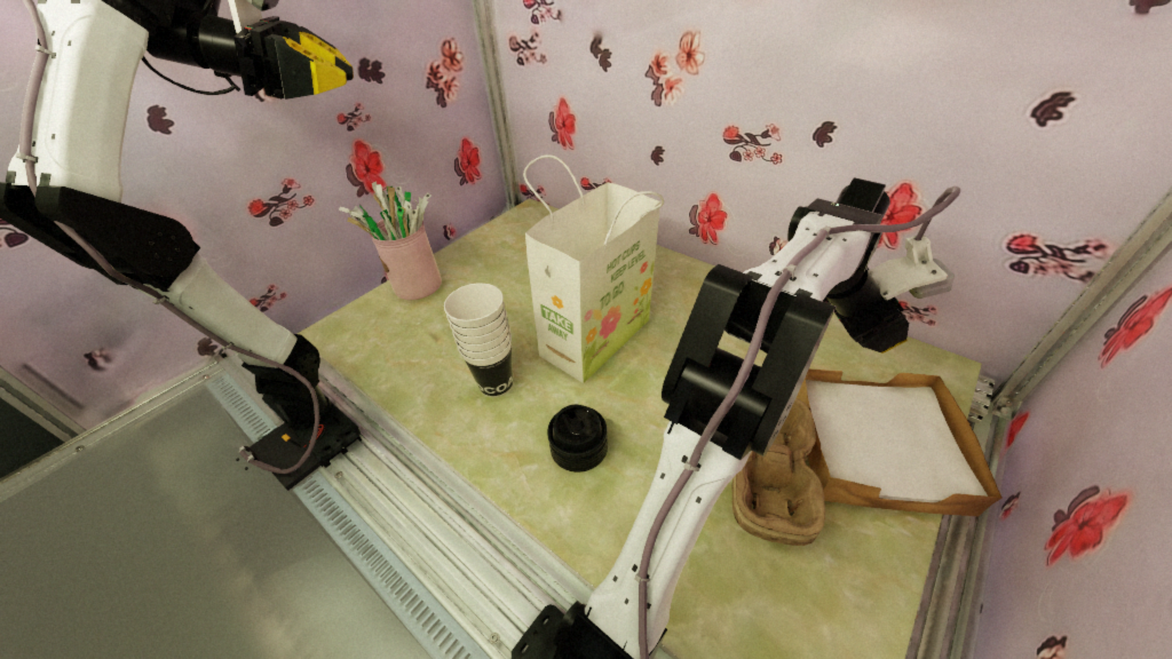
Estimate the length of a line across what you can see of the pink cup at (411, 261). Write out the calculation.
Physical span ≈ 10.4 cm
Endpoints: (384, 270), (433, 254)
Span in the image = sqrt((433 - 384)^2 + (270 - 254)^2) = 52 px
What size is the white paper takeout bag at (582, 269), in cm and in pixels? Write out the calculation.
Physical span ≈ 32.2 cm
Endpoints: (569, 373), (593, 189)
Span in the image = sqrt((593 - 569)^2 + (373 - 189)^2) = 186 px
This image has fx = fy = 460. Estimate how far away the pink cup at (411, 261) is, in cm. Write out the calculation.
Distance = focal length * physical span / span in the image = 460 * 10.4 / 52 = 92.0 cm
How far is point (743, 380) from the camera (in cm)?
29.9
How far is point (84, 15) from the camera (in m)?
0.418
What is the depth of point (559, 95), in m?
1.076
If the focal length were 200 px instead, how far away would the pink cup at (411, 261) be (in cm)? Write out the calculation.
Distance = focal length * physical span / span in the image = 200 * 10.4 / 52 = 40.0 cm
